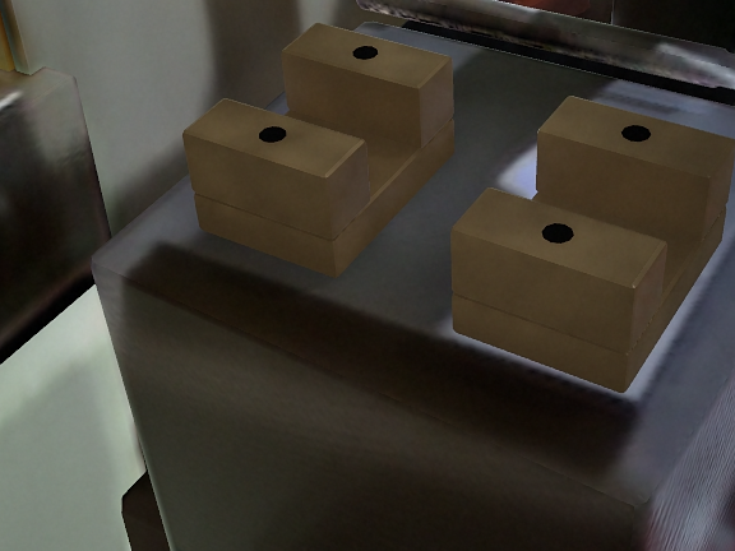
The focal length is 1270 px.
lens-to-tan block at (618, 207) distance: 8.8 in.
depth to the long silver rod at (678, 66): 11.0 in.
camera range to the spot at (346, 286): 9.0 in.
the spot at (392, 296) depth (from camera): 8.9 in.
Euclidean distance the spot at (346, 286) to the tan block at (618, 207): 2.0 in.
